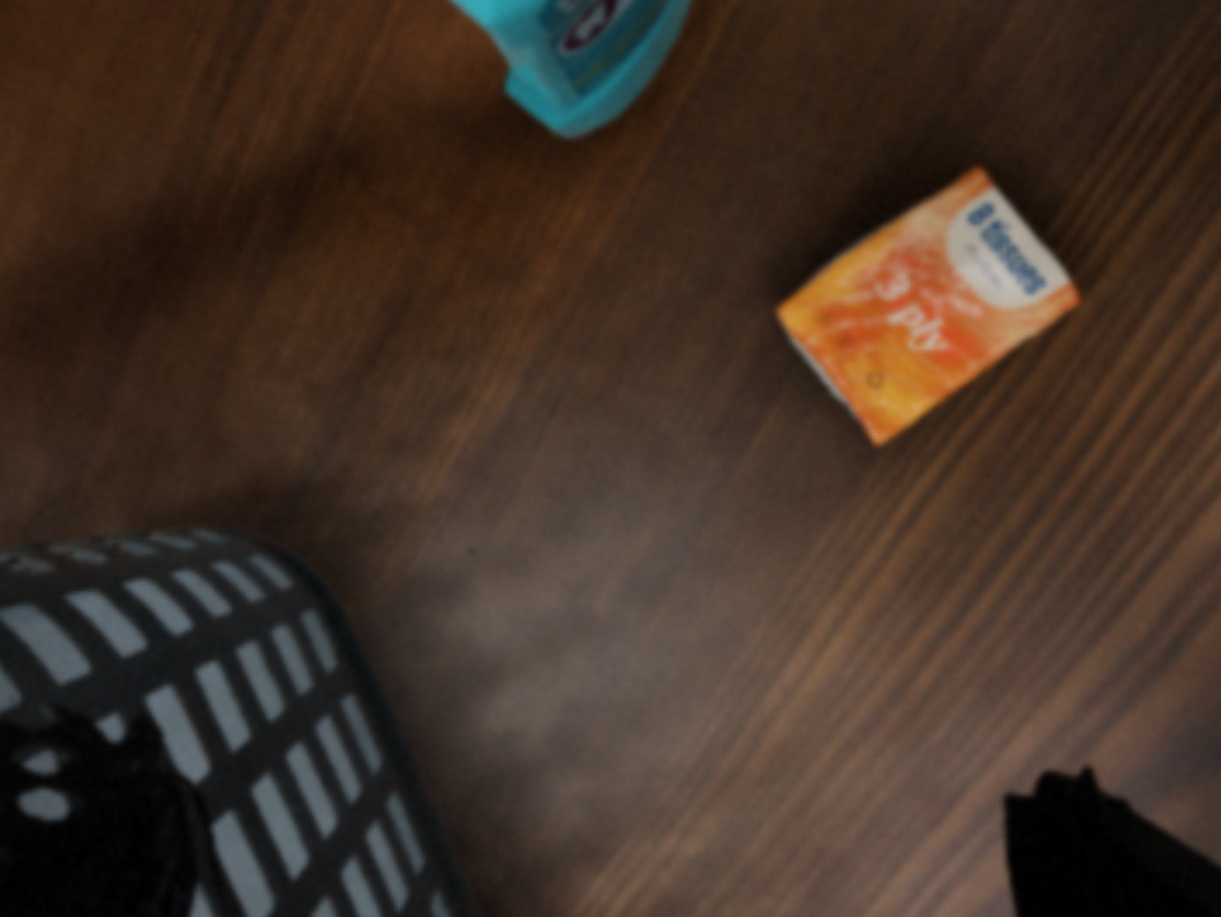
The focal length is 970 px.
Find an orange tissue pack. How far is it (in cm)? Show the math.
Location: (918, 268)
Edges: (875, 230), (977, 373)
Apparent size = sqrt((977 - 875)^2 + (373 - 230)^2) = 176 px
True size: about 5.5 cm
Depth = focal length * true size / apparent size = 970 * 5.5 / 176 = 30.3 cm
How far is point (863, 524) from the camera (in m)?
0.337
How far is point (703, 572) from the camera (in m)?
0.348
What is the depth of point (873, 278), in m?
0.310
